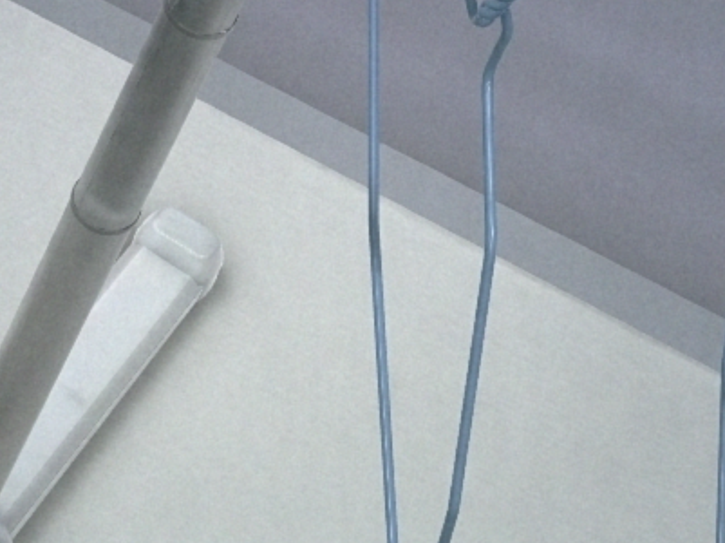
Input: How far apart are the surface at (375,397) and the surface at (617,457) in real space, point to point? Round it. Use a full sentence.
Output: A string stretched from the surface at (375,397) to the surface at (617,457) would measure 0.1m.
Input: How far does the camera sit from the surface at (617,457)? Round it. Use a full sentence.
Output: The camera's distance to the surface at (617,457) comes out to 1.9m.
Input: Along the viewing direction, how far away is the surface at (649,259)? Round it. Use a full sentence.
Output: From where the picture was taken, the surface at (649,259) is about 2.0m away.
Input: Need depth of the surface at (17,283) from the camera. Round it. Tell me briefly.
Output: From the lens, the surface at (17,283) is about 1.9m away.
